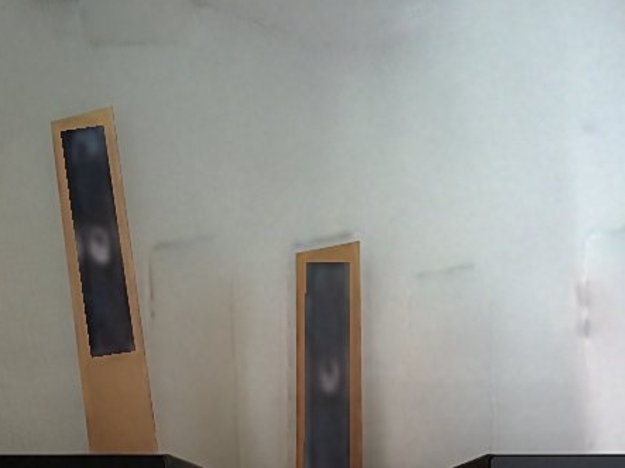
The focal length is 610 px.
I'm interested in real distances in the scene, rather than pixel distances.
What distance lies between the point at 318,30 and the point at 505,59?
0.048 meters

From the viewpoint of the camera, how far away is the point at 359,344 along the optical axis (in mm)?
145

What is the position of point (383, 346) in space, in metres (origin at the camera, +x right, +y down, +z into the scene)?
(0.017, 0.027, 0.146)

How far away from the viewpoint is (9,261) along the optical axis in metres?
0.152

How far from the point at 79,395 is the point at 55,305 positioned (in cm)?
2.3

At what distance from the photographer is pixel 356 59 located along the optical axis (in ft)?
0.513

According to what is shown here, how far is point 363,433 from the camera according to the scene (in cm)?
14.4

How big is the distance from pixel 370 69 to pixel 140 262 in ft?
0.244

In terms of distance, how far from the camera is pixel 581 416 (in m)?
0.142

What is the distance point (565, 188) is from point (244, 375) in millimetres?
91

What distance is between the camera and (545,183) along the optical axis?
0.151 metres

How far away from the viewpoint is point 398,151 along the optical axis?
15.3 centimetres

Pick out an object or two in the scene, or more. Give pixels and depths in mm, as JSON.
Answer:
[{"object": "tan strip", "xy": [336, 412], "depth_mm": 143}]

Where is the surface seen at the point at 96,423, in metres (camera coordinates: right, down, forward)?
(-0.051, 0.045, 0.144)

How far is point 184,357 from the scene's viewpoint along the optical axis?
14.7 centimetres
